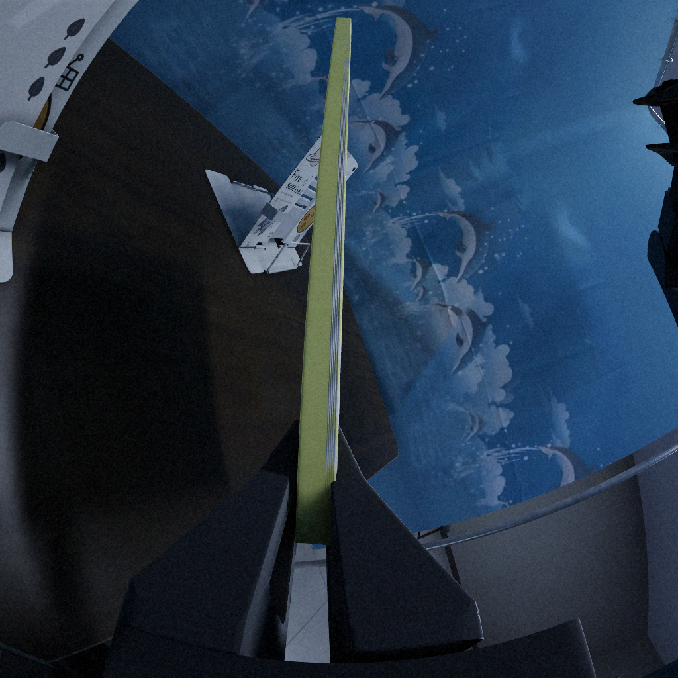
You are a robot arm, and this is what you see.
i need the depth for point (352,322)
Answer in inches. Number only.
30.7
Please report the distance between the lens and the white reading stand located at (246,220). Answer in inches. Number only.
18.0
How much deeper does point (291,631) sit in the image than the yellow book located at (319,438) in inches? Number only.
38.1
